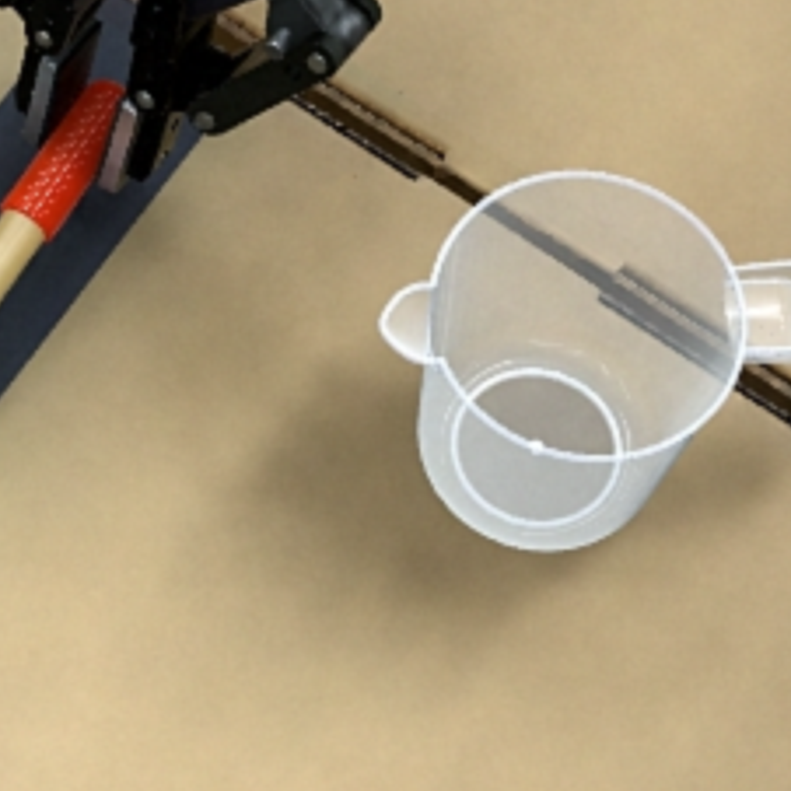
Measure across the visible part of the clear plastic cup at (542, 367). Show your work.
Real span ~ 10.2 cm
Opposite edges: (416, 427), (765, 262)
Span in the image = sqrt((765 - 416)**2 + (427 - 262)**2) = 386 px
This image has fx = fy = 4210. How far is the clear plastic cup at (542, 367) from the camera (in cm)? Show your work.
Depth = focal length * real span / span in the image = 4210 * 10.2 / 386 = 111.2 cm
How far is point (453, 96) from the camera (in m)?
1.20
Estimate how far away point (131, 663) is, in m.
1.14
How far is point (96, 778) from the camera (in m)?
1.12
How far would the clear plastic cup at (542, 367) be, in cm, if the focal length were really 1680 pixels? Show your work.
Depth = focal length * real span / span in the image = 1680 * 10.2 / 386 = 44.4 cm
